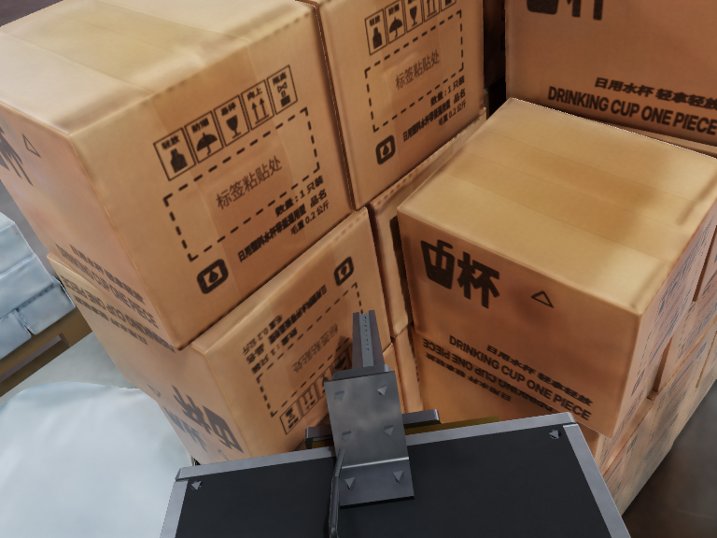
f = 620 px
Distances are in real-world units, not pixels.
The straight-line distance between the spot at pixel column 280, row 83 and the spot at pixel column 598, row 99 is 216 mm.
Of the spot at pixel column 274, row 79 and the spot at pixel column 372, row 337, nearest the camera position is the spot at pixel column 274, row 79.
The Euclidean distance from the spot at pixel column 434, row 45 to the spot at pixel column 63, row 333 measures 1941 mm.
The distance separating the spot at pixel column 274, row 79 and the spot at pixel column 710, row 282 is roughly 392 mm.
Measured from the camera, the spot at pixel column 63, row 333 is 1996 mm away.
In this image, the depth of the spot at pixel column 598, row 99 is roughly 393 mm.
